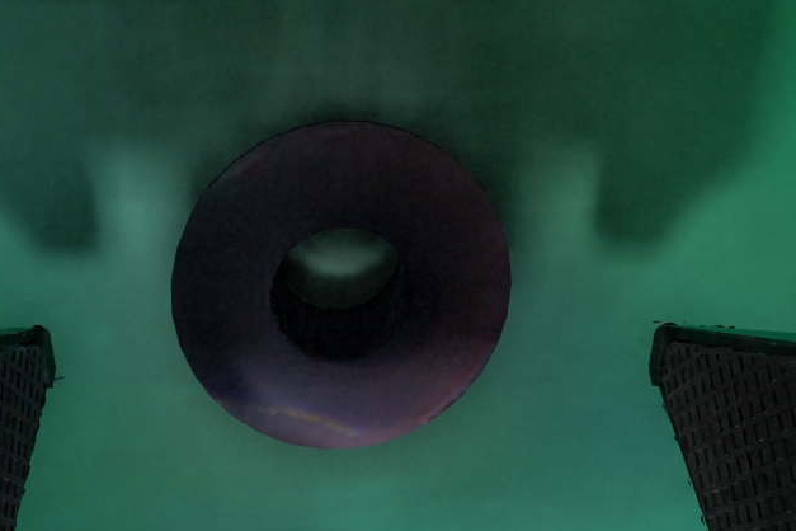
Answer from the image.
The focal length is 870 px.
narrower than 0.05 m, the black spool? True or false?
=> true
